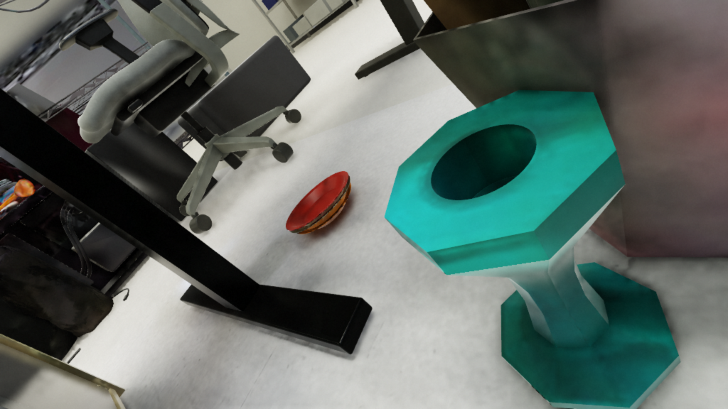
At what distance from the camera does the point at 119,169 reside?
142.0 centimetres

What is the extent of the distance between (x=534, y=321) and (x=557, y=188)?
17.9 centimetres

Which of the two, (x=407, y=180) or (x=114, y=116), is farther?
(x=114, y=116)

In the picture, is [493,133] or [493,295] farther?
[493,295]

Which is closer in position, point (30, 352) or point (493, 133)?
point (493, 133)

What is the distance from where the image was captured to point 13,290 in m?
1.11

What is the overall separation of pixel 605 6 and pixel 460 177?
0.401 ft

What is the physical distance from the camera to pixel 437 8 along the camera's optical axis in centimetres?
25.9

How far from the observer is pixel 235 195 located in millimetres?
1322

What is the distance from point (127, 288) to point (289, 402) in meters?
1.18

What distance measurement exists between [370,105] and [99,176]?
77.9 cm

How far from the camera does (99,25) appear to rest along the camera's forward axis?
132.4 centimetres

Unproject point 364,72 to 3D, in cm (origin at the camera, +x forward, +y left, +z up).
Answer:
(134.2, -0.1, 51.9)

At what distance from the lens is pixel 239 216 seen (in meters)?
1.11

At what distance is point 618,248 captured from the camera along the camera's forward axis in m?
0.33

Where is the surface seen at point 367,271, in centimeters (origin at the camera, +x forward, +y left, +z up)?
(54.1, -0.5, -10.6)

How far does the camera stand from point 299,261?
0.69 m
